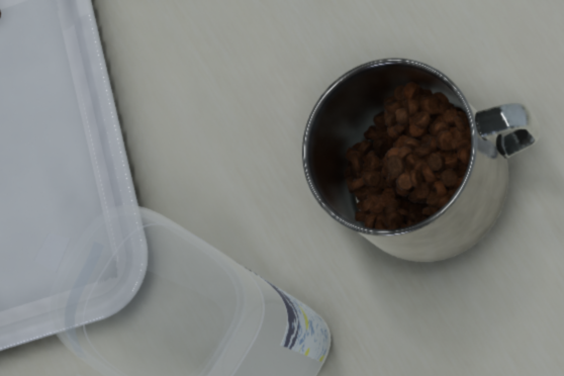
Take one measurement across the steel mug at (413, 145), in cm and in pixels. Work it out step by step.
Real size ≈ 8.0 cm
Edge pixels: (366, 238), (449, 77)
Size in the image = √((449 - 366)² + (238 - 77)²) = 181 px
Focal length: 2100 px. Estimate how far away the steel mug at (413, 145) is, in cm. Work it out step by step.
Distance = focal length × real size / size in the image = 2100 × 8.0 / 181 = 92.8 cm
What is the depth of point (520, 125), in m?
0.931
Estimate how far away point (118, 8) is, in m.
1.071
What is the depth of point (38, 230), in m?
1.065
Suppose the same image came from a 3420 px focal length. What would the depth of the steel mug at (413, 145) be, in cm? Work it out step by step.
Distance = focal length × real size / size in the image = 3420 × 8.0 / 181 = 151.2 cm
